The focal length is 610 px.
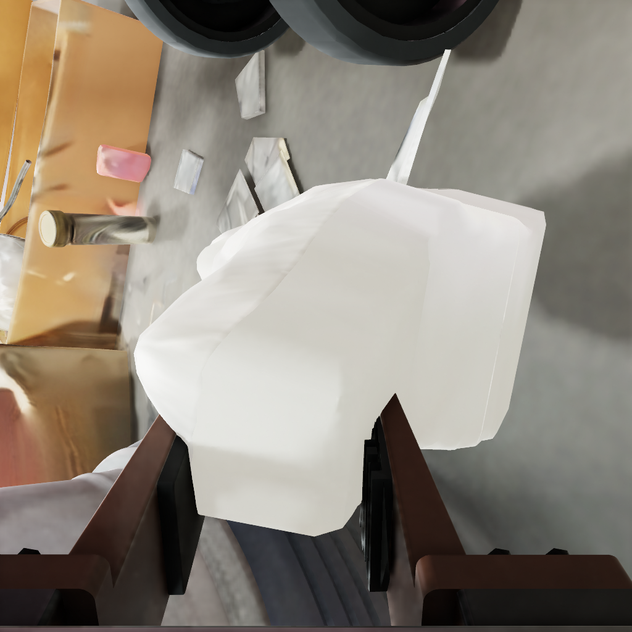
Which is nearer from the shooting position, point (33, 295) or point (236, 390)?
point (236, 390)

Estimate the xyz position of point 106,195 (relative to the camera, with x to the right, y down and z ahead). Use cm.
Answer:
(-31.9, -18.4, 93.1)

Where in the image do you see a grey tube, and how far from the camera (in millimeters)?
[18, 180], 891 millimeters

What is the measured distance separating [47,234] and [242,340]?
29.57 inches

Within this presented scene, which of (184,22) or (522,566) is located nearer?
(522,566)

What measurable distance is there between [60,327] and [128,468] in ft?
2.949

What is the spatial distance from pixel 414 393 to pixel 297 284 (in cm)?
4.8

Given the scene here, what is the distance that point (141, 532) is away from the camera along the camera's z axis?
0.097 meters

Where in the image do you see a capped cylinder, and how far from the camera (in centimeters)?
(89, 230), 79.3 centimeters

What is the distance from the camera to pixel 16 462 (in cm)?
79.4

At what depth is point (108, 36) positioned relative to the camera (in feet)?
2.914

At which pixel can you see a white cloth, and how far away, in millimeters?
(251, 420), 111 millimeters

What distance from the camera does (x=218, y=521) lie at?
365 mm

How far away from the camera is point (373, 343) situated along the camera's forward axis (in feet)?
0.377

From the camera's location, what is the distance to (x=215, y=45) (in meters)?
0.550

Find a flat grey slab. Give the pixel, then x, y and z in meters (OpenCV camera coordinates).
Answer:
(187, 165), at (-0.168, -0.196, 0.795)

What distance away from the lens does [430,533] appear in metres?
0.094

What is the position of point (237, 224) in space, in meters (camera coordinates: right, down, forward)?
(-0.085, -0.098, 0.657)

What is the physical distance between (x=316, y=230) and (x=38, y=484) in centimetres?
38.4

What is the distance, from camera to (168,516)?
0.109m

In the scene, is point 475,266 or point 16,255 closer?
point 475,266
